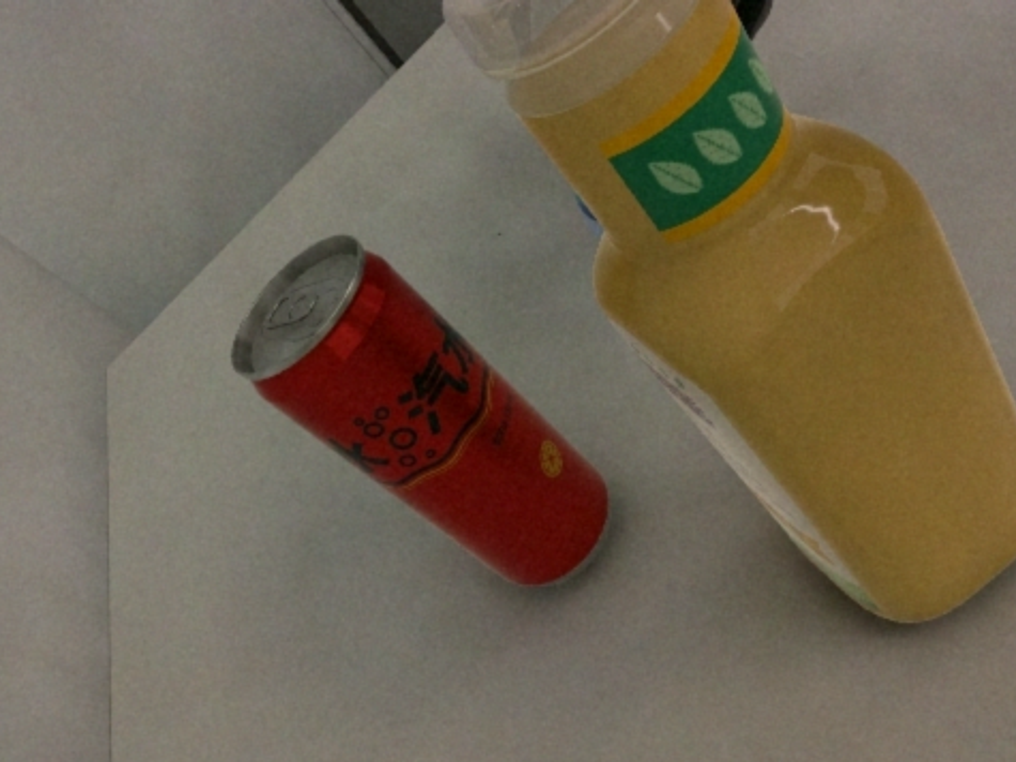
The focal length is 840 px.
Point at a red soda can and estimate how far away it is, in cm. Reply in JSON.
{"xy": [484, 469], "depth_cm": 27.4}
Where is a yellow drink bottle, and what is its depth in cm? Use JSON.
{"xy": [914, 471], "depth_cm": 19.2}
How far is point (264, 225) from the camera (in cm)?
77.7
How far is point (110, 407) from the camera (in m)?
0.753
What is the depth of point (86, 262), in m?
0.920
